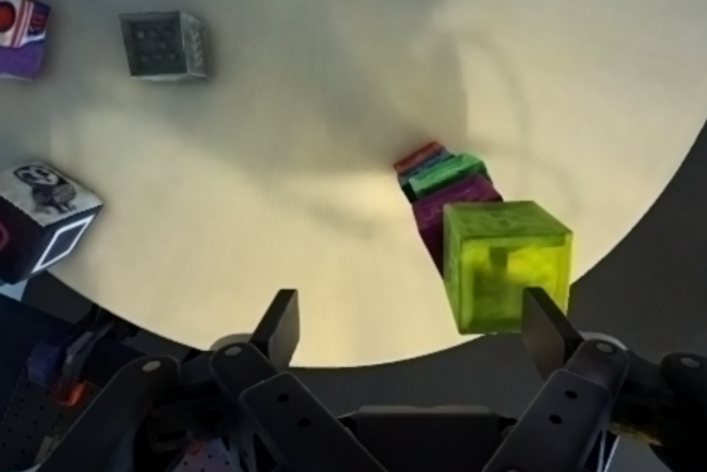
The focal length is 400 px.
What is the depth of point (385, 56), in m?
0.430
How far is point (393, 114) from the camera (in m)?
0.443
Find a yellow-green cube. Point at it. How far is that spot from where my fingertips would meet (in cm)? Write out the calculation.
Where the fingertips would meet: at (409, 296), depth: about 16.7 cm
Yellow-green cube: at (472, 271), depth: about 19.6 cm
Ahead = object depth - fingertip depth = 19.6 - 16.7 = 2.9 cm
Right of the fingertips: about 3.2 cm
Down from the fingertips: about -0.4 cm
Straight-line distance = sqrt(ahead^2 + right^2 + down^2) = sqrt(2.9^2 + 3.2^2 + (-0.4)^2) = 4.3 cm
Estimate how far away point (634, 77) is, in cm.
44.4
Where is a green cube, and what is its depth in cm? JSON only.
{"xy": [423, 185], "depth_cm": 31.7}
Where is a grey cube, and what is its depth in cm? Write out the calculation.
Position in the image: (174, 32)
Edge pixels: (162, 10), (167, 80)
Span in the image = sqrt((167 - 162)^2 + (80 - 10)^2) = 70 px
Physical span: about 6.7 cm
Depth = focal length * physical span / span in the image = 400 * 6.7 / 70 = 38.3 cm
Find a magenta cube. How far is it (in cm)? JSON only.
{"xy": [478, 186], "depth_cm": 27.5}
